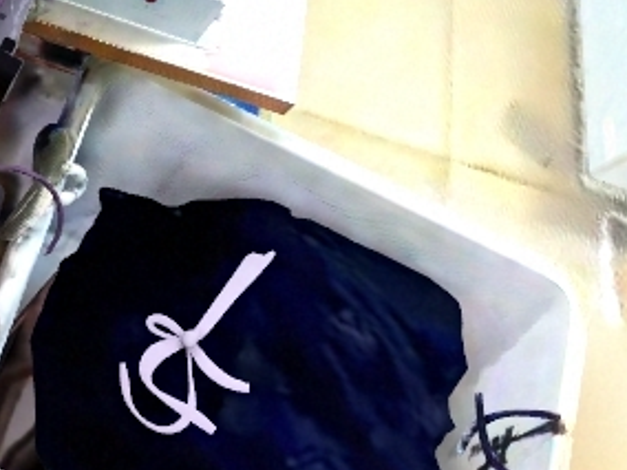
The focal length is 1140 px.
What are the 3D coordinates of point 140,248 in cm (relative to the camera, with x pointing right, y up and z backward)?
(-27.5, -2.1, -179.8)

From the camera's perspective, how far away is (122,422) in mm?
1692

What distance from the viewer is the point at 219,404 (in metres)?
1.771

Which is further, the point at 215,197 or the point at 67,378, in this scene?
the point at 215,197

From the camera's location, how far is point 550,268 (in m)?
1.957

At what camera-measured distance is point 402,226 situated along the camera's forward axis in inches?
75.37

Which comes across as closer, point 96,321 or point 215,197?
point 96,321

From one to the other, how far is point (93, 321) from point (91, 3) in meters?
0.484

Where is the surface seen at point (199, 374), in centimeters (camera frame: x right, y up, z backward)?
(-17.7, -21.5, -177.2)

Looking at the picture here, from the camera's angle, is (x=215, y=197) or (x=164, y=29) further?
(x=215, y=197)

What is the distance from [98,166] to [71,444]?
53.4cm

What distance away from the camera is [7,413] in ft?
6.136

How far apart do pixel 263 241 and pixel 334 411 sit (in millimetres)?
299

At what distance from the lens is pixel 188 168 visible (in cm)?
191.1

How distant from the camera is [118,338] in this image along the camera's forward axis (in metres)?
1.732

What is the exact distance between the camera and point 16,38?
0.948m

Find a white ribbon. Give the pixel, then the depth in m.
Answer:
[153,351], 1.742 m

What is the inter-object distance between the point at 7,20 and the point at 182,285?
35.74 inches
